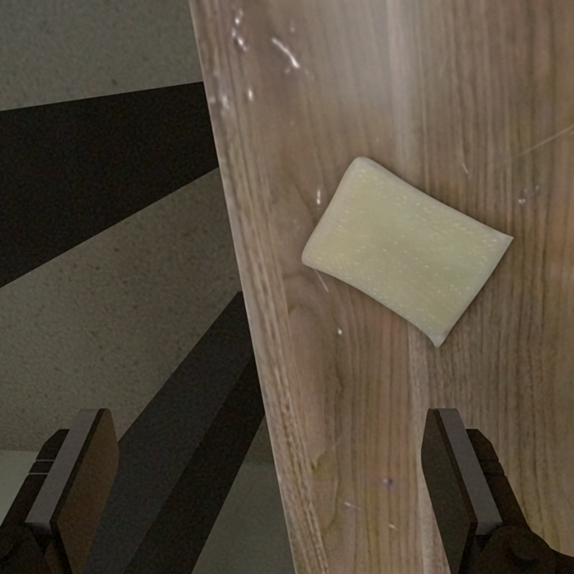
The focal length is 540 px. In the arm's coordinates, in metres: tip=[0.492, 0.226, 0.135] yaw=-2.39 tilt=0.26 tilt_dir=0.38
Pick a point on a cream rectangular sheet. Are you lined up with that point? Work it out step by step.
Cream rectangular sheet: at (418, 278)
Spot straight below the gripper: (353, 227)
Error right in the picture ≈ 0.040 m
Error up in the picture ≈ -0.030 m
Picture right, in the arm's axes = (cos(yaw), sin(yaw)) = (cos(-2.39), sin(-2.39)) = (-0.731, -0.683)
Picture up, in the arm's axes = (-sin(yaw), cos(yaw)) = (0.683, -0.731)
Move = error right * picture right + error up * picture up = 0.040 * (-0.731, -0.683) + (-0.030) * (0.683, -0.731) = (-0.050, -0.005) m
Target = tip + move = (0.492, 0.226) + (-0.050, -0.005) = (0.442, 0.221) m
Distance to move = sqrt((-0.050)^2 + (-0.005)^2) = 0.050 m
Lined up (within 0.02 m)? 0.050 >= 0.02, so no
